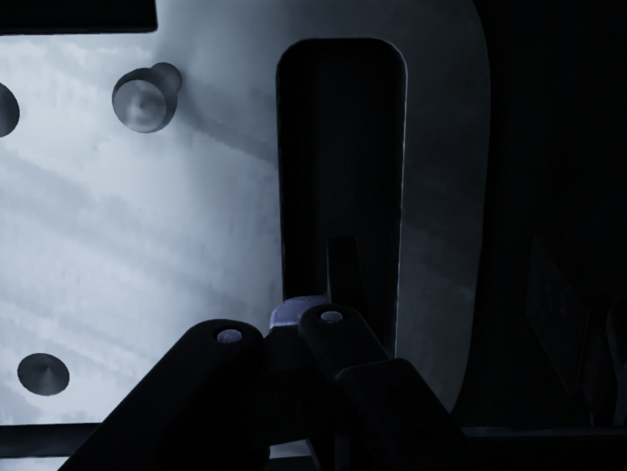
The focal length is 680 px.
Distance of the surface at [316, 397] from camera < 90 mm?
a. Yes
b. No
b.
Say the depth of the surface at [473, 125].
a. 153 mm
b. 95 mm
a.
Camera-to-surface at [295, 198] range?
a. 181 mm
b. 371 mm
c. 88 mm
a.
